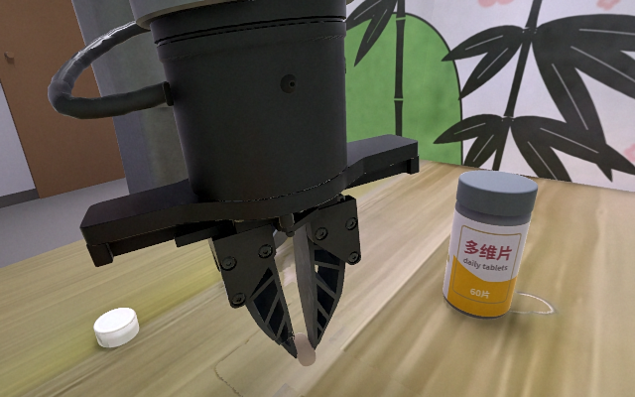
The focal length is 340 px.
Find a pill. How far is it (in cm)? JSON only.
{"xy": [303, 348], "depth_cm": 18.5}
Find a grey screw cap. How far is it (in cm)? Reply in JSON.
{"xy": [511, 194], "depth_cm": 22.7}
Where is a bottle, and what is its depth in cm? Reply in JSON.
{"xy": [479, 235], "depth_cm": 24.4}
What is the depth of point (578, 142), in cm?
53.7
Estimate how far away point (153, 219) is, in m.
0.121
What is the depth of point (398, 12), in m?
0.632
